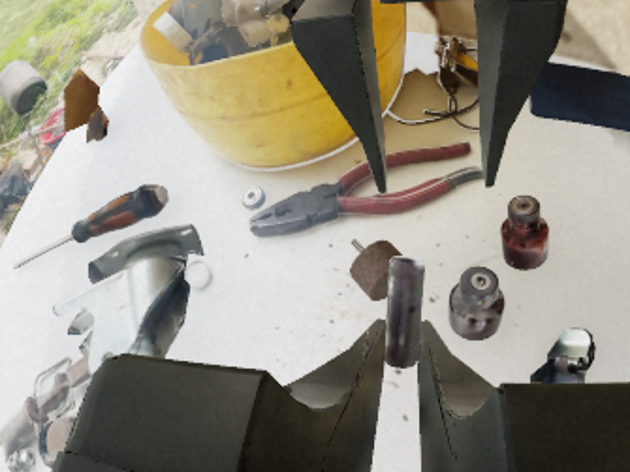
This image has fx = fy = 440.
**Question:** Quick one: depth of the red handled pliers at [315, 204] (inches)? Number only.
**Answer:** 13.7

**Question:** What is the distance between the camera and the dark grey pin at [405, 311] (inches)? Number only.
**Answer:** 5.5

**Question:** From the camera's point of view, which is nearer: the red-brown stepped cylinder at [516, 234] or the black tablet at [583, 96]?
**Answer:** red-brown stepped cylinder

